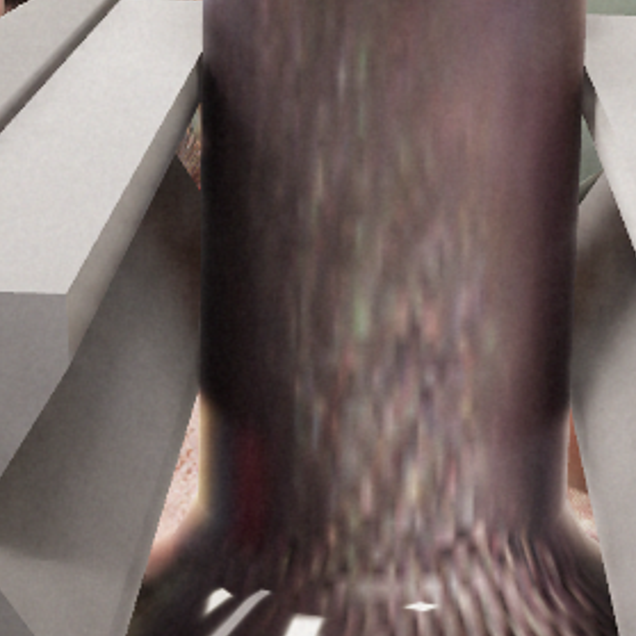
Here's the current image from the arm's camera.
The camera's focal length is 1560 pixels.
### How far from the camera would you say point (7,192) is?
2.7in.

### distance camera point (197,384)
3.9in.

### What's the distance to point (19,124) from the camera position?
3.1in.

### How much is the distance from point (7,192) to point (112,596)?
0.7in.

